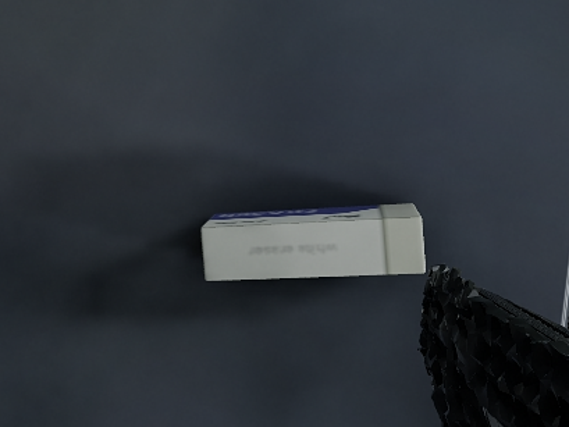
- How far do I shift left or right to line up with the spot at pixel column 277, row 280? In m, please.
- right: 0.021 m
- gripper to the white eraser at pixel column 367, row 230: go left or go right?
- right
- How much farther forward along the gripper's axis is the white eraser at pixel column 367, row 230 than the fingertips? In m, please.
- about 0.027 m
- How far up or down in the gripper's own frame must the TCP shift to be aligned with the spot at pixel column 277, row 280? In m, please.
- down: 0.023 m
